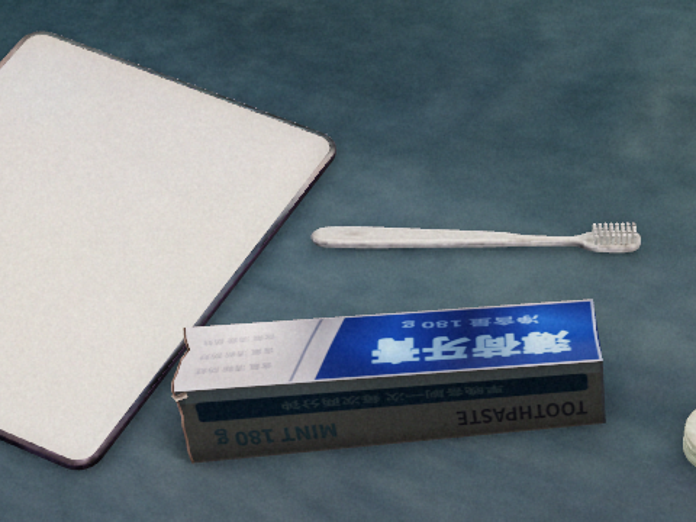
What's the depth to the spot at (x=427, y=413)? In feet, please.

~6 ft.

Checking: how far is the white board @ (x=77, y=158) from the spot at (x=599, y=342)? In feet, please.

~1 ft.

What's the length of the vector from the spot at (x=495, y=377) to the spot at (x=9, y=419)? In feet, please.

~1 ft.

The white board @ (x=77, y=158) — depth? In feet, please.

~6 ft.

